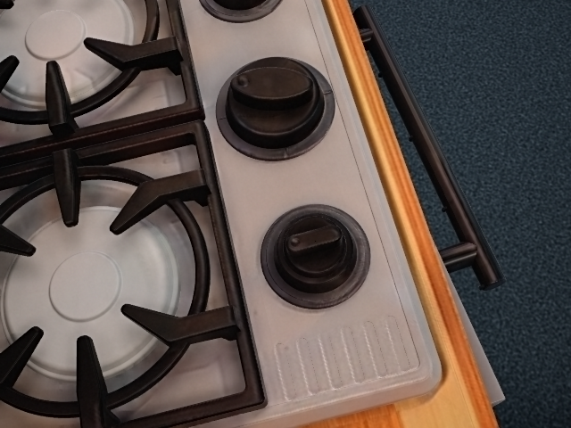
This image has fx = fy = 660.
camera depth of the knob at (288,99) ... 31.3 centimetres.
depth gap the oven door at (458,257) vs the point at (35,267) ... 6.7 centimetres.
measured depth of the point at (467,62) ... 100.7 centimetres.
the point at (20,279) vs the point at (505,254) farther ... The point at (505,254).
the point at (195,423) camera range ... 27.5 centimetres.
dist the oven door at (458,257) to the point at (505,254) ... 55.0 centimetres.
